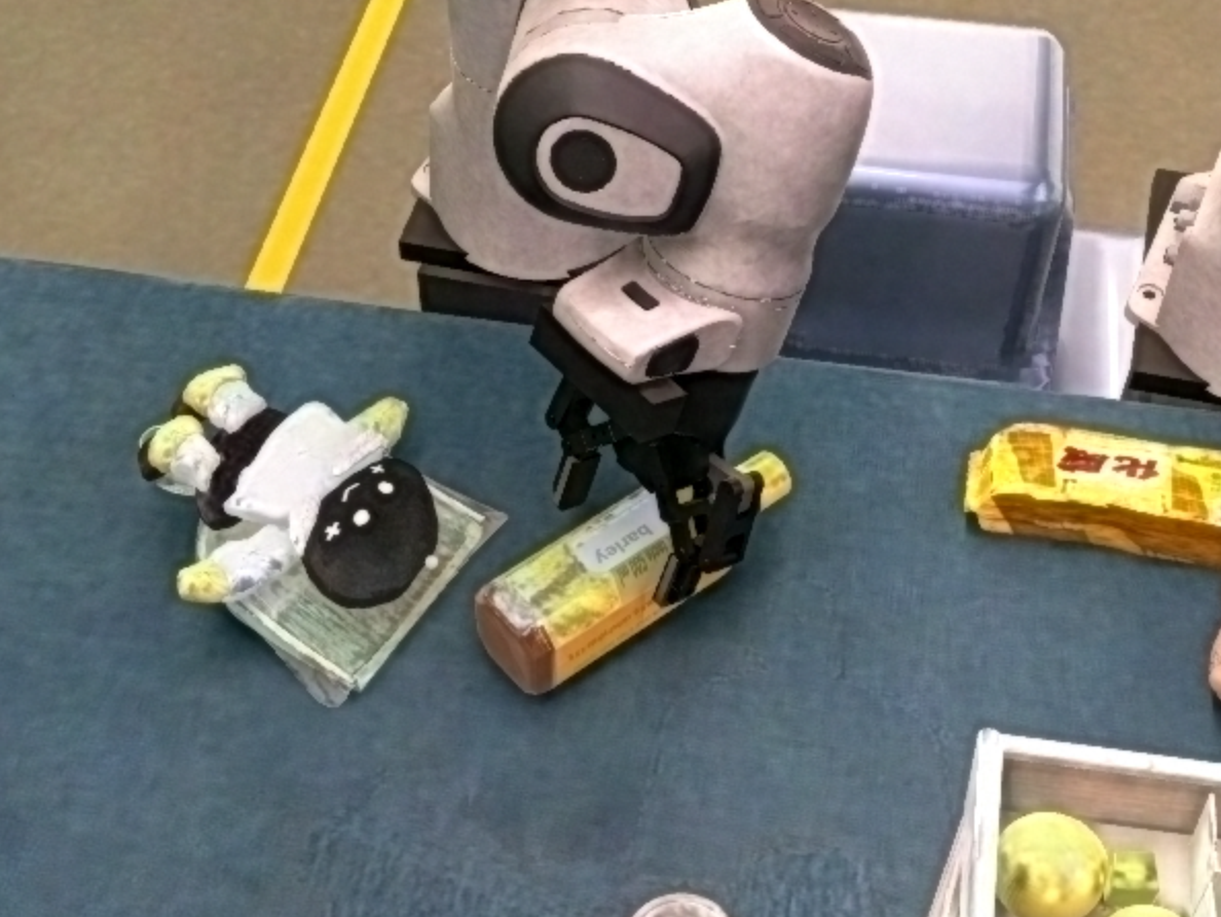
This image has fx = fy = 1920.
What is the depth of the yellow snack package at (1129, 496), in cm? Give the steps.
Real size: about 6.8 cm
Edge pixels: (1121, 548), (1139, 440)
Apparent size = sqrt((1139 - 1121)^2 + (548 - 440)^2) = 109 px
Distance = focal length * real size / apparent size = 1920 * 6.8 / 109 = 119.8 cm
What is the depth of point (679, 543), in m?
1.07
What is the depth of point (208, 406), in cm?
113.8
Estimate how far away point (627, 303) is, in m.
0.97
